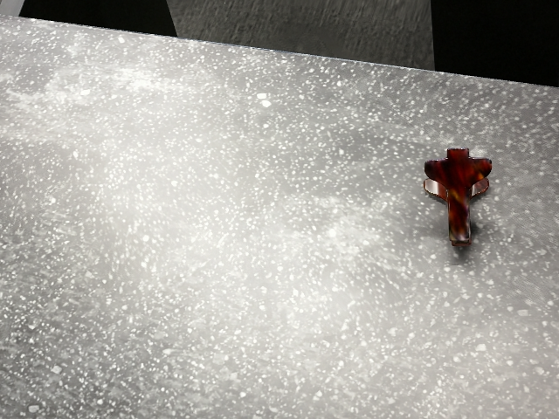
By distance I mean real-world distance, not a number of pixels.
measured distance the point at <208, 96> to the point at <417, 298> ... 20.7 cm.
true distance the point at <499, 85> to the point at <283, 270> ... 18.9 cm.
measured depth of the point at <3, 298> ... 76.0 cm.
